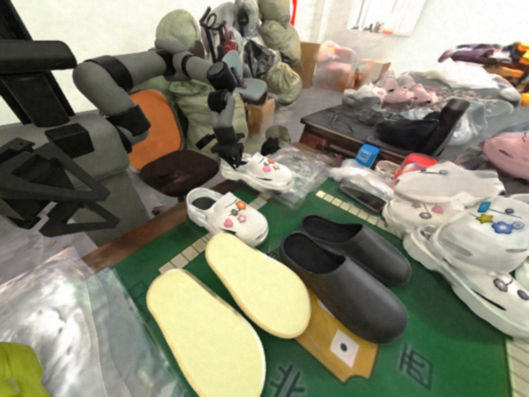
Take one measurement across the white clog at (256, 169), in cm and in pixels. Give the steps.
True size ≈ 10.4 cm
Edge pixels: (251, 186), (262, 155)
Size in the image = sqrt((262 - 251)^2 + (186 - 155)^2) = 33 px
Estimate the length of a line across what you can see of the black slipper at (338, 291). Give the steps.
True size ≈ 11.2 cm
Edge pixels: (326, 307), (359, 266)
Size in the image = sqrt((359 - 326)^2 + (307 - 266)^2) = 53 px
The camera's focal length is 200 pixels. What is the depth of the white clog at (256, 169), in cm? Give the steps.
Distance from the camera = focal length * true size / size in the image = 200 * 10.4 / 33 = 63.0 cm
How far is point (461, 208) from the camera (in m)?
0.570
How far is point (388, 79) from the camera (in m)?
1.245
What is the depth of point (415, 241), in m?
0.526
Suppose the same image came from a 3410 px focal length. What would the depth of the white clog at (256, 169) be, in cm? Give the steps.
Distance from the camera = focal length * true size / size in the image = 3410 * 10.4 / 33 = 1074.7 cm
